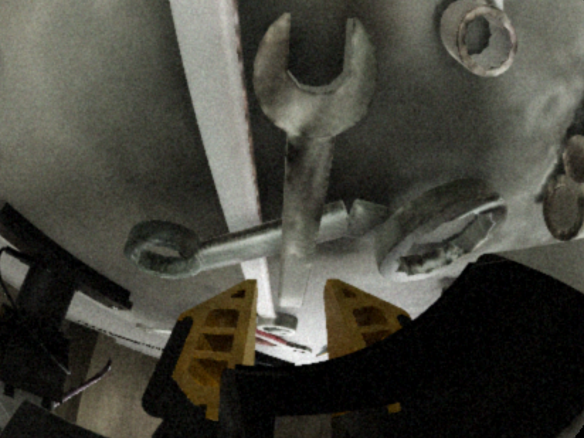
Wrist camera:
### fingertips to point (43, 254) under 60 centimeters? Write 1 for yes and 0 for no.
1

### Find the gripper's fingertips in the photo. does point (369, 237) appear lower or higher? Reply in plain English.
Point (369, 237) is higher in the photo.

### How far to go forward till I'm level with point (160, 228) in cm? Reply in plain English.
Close to 0.8 centimeters.

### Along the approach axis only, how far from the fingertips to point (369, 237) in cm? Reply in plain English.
0.8 centimeters more.

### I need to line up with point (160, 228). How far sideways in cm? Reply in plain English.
Close to 5.4 centimeters to the left.

